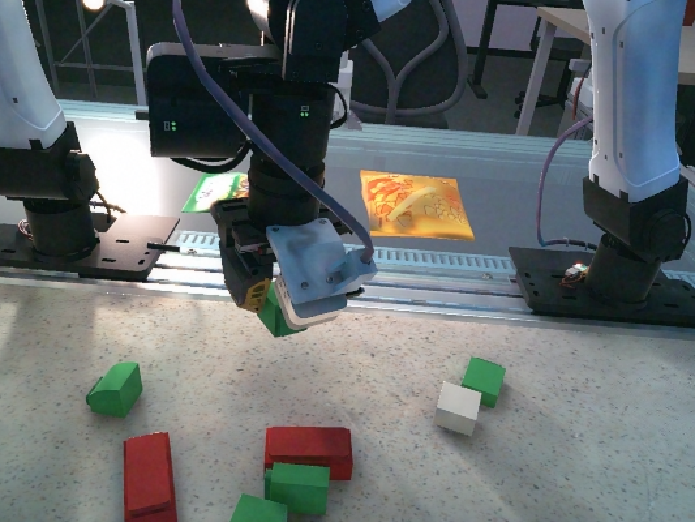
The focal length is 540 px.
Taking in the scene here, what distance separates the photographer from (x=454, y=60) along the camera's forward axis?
182.3 centimetres

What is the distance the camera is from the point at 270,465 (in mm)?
384

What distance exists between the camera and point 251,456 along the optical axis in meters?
0.410

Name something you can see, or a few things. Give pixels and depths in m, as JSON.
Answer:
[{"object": "yellow snack bag", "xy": [385, 195], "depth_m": 0.741}, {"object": "small beige toy brick", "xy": [463, 419], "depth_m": 0.432}, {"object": "red toy brick", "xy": [157, 471], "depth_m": 0.364}, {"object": "small green toy brick", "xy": [310, 491], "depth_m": 0.360}]

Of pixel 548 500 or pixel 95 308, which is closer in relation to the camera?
pixel 548 500

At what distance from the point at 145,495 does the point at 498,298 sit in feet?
1.365

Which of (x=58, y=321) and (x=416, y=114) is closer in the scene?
(x=58, y=321)

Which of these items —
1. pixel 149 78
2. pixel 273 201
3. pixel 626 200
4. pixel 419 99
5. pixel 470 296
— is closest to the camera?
pixel 149 78

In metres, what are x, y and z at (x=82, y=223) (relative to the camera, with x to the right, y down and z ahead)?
(-0.283, -0.040, 0.568)

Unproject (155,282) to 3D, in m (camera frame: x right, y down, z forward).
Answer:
(-0.213, 0.024, 0.596)

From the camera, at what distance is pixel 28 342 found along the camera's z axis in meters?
0.489

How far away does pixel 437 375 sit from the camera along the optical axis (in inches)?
19.72

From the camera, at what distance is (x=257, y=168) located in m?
0.392

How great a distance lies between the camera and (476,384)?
0.473 metres

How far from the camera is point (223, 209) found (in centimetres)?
42.9

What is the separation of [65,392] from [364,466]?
0.836 ft

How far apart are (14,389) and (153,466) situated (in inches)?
6.54

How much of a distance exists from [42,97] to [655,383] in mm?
621
